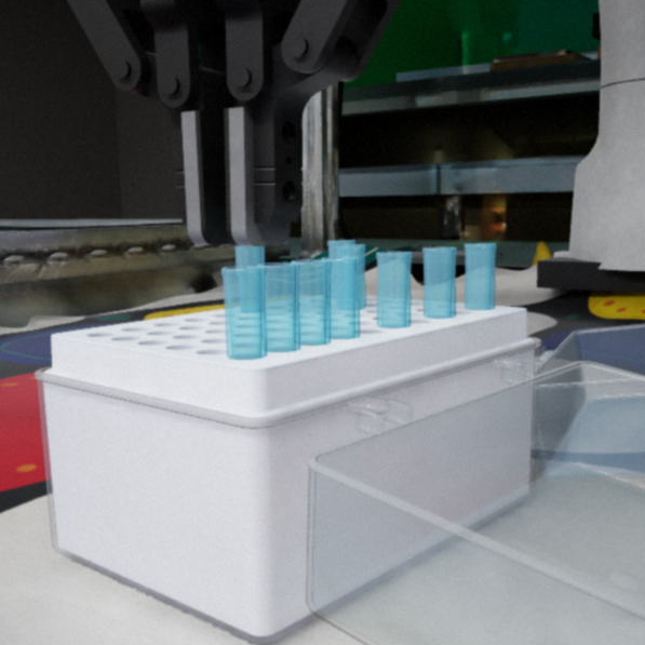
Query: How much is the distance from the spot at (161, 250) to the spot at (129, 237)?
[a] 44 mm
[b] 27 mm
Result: a
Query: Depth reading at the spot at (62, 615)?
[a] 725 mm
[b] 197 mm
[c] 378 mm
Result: b
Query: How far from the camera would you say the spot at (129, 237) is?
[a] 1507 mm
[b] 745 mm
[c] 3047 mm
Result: b
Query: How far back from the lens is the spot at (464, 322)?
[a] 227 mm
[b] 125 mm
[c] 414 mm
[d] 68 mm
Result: a
